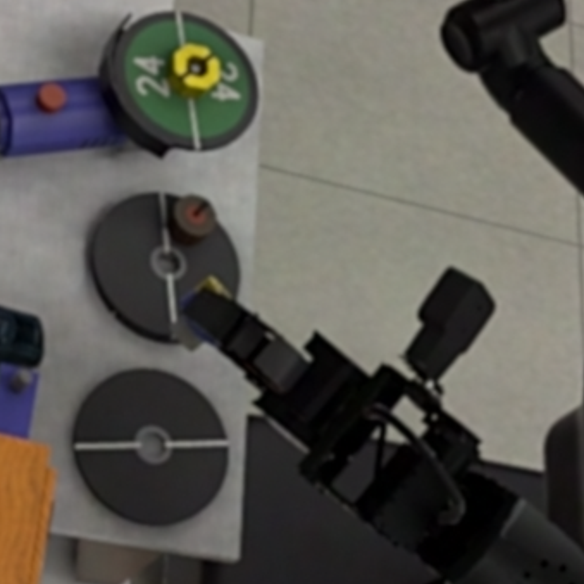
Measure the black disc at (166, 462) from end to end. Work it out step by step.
Physical size ≈ 13.9 cm
Edges: (93, 389), (208, 504)
Size in the image = √((208 - 93)² + (504 - 389)²) = 163 px
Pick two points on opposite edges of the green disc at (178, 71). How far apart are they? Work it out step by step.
Physical size ≈ 14.0 cm
Edges: (131, 24), (242, 135)
Size in the image = √((242 - 131)² + (135 - 24)²) = 157 px
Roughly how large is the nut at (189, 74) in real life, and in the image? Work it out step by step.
Physical size ≈ 4.8 cm
Edges: (174, 90), (211, 53)
Size in the image = √((211 - 174)² + (90 - 53)²) = 52 px
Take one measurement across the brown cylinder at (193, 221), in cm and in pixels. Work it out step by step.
Physical size ≈ 4.0 cm
Edges: (174, 205), (208, 235)
Size in the image = √((208 - 174)² + (235 - 205)²) = 45 px
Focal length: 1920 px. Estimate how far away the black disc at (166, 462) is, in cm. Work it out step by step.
Depth = focal length · physical size / size in the image = 1920 · 13.9 / 163 = 163.7 cm
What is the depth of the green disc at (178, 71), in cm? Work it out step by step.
Depth = focal length · physical size / size in the image = 1920 · 14.0 / 157 = 171.2 cm
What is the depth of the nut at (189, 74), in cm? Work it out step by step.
Depth = focal length · physical size / size in the image = 1920 · 4.8 / 52 = 177.2 cm
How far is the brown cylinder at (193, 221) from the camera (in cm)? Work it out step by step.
Depth = focal length · physical size / size in the image = 1920 · 4.0 / 45 = 170.7 cm
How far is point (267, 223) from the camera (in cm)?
297.6
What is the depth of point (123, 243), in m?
1.696
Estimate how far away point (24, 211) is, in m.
1.684
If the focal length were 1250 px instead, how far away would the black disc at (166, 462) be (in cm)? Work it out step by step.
Depth = focal length · physical size / size in the image = 1250 · 13.9 / 163 = 106.6 cm
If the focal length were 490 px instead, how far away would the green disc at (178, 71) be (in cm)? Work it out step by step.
Depth = focal length · physical size / size in the image = 490 · 14.0 / 157 = 43.7 cm
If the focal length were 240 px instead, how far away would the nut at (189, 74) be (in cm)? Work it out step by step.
Depth = focal length · physical size / size in the image = 240 · 4.8 / 52 = 22.2 cm
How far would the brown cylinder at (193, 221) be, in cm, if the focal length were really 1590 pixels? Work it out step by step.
Depth = focal length · physical size / size in the image = 1590 · 4.0 / 45 = 141.3 cm
